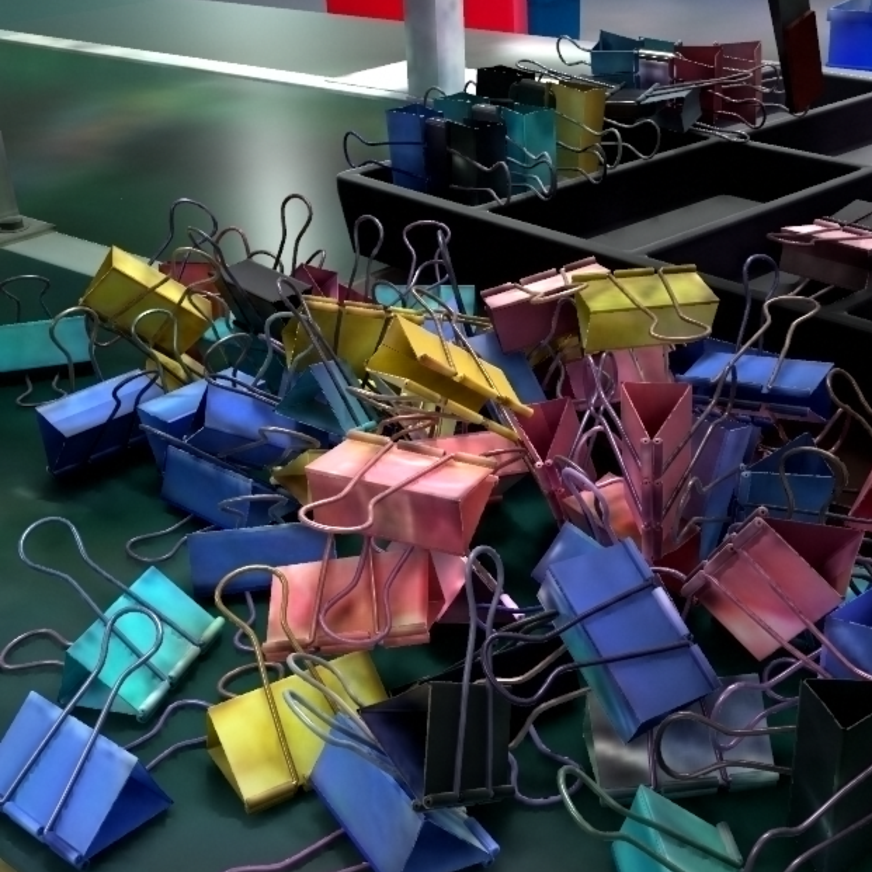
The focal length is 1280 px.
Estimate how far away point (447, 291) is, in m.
0.65
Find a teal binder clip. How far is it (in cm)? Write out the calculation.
Location: (195, 622)
Edge pixels: (58, 701), (122, 583)
Span in the image = √((122 − 58)² + (701 − 583)²) = 134 px
Actual span ≈ 4.3 cm
Distance = focal length × actual span / span in the image = 1280 × 4.3 / 134 = 41.1 cm
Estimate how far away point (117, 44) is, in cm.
153.7
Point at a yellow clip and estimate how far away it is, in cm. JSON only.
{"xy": [139, 291], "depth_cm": 57.8}
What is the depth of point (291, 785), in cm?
36.8
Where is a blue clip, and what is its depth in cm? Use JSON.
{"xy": [346, 774], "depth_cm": 35.5}
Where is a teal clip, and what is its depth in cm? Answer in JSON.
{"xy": [343, 402], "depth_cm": 49.6}
